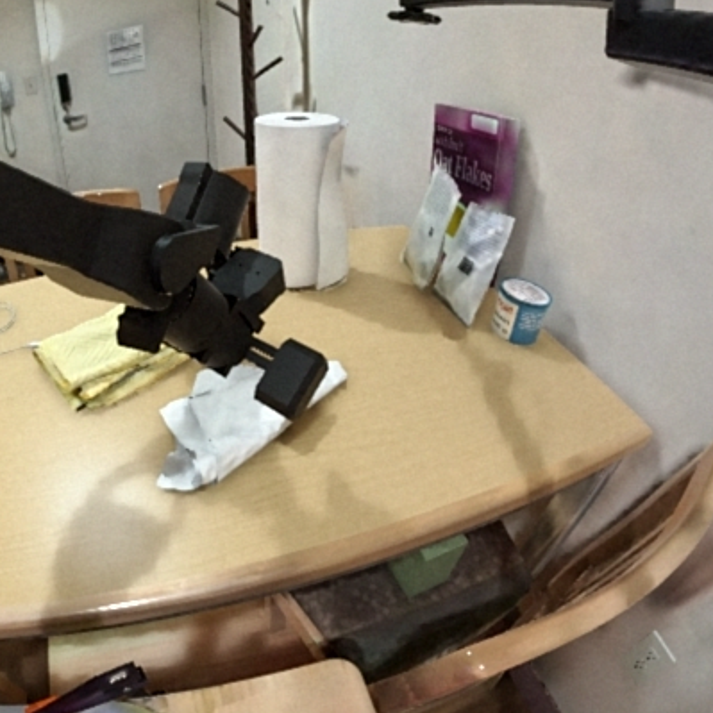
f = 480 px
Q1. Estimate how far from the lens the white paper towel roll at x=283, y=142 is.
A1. That's 67 cm.

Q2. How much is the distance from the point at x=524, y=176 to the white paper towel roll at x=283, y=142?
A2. It comes to 42 cm.

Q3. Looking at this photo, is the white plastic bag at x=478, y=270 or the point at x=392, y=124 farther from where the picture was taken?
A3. I think the point at x=392, y=124.

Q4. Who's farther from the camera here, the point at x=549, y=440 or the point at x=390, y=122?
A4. The point at x=390, y=122.

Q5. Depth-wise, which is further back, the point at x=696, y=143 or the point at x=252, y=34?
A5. I think the point at x=252, y=34.

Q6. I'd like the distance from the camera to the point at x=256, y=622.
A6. It's roughly 104 cm from the lens.

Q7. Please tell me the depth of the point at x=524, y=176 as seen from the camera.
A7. Estimated at 78 cm.

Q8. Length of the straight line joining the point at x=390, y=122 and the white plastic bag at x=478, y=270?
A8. roughly 56 cm

